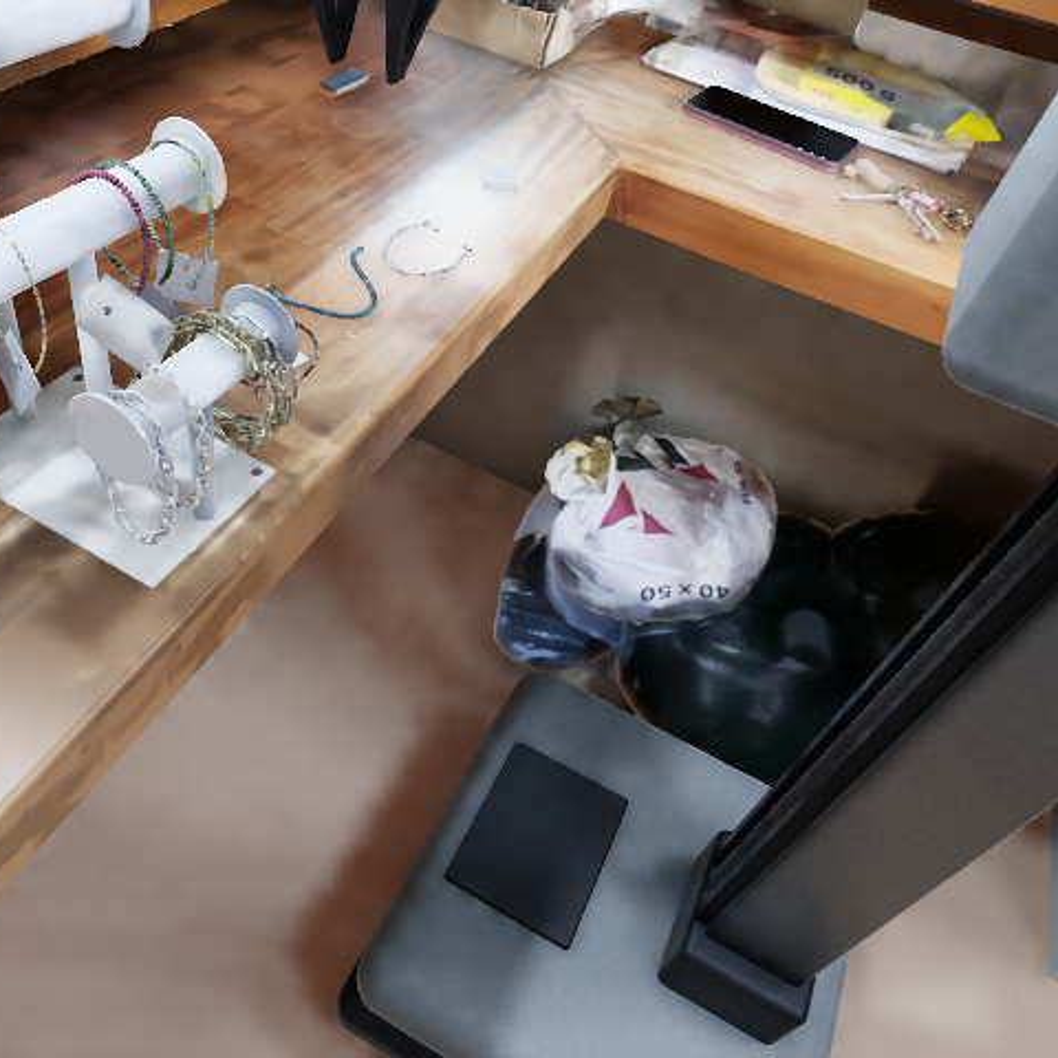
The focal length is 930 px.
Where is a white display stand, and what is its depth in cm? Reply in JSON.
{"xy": [82, 221], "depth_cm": 37.0}
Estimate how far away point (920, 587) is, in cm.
127.8
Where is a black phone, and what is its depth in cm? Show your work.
Location: (741, 111)
Endpoints: (692, 96), (848, 158)
Apparent size = √((848 − 692)² + (158 − 96)²) = 168 px
True size ≈ 16.3 cm
Depth = focal length × true size / apparent size = 930 × 16.3 / 168 = 90.2 cm
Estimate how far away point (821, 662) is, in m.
1.280
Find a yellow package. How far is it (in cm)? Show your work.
Location: (818, 62)
Endpoints: (768, 48), (996, 128)
Apparent size = √((996 − 768)² + (128 − 48)²) = 242 px
True size ≈ 23.9 cm
Depth = focal length × true size / apparent size = 930 × 23.9 / 242 = 91.8 cm
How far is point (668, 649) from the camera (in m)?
1.314
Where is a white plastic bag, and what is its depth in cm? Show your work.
Location: (635, 536)
Endpoints: (548, 460), (752, 586)
Apparent size = √((752 − 548)² + (586 − 460)²) = 240 px
True size ≈ 32.4 cm
Depth = focal length × true size / apparent size = 930 × 32.4 / 240 = 125.5 cm
